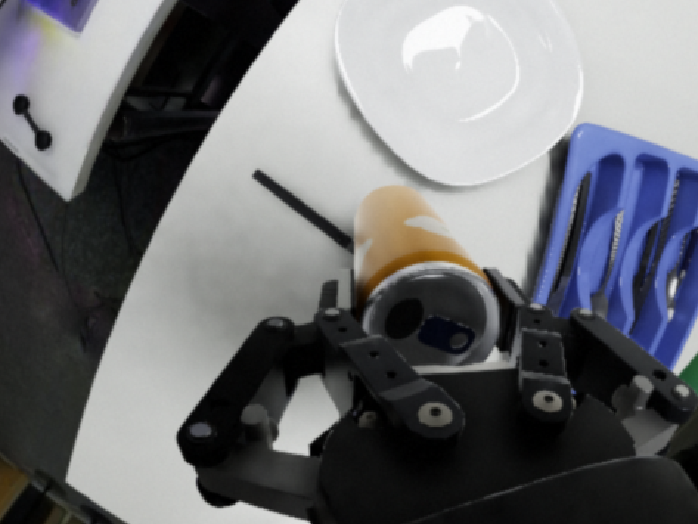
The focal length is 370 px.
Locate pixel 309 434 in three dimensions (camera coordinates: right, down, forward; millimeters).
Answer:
(-52, 234, 465)

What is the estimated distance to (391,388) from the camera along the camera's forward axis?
0.266ft

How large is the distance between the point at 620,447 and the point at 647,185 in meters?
0.388

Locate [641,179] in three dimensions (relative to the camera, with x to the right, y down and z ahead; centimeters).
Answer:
(32.8, -8.6, 32.0)

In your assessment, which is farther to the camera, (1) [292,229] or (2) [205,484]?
(1) [292,229]

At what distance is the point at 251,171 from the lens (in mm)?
342

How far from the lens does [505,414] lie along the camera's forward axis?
0.076 meters

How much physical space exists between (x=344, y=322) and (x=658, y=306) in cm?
45.0

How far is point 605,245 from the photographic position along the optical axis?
352mm

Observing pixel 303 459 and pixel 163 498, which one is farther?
pixel 163 498

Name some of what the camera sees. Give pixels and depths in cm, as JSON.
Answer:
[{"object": "white bowl", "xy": [467, 50], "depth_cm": 28.9}, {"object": "blue cutlery holder", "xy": [636, 173], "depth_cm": 32.0}]

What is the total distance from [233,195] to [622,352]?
33.9 centimetres

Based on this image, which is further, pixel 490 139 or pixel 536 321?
pixel 490 139

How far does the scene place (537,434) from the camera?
0.215ft

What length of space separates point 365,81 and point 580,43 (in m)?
0.232

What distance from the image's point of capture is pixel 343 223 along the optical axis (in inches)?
14.06

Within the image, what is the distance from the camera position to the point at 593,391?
0.330ft

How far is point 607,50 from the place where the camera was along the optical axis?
27.7 centimetres
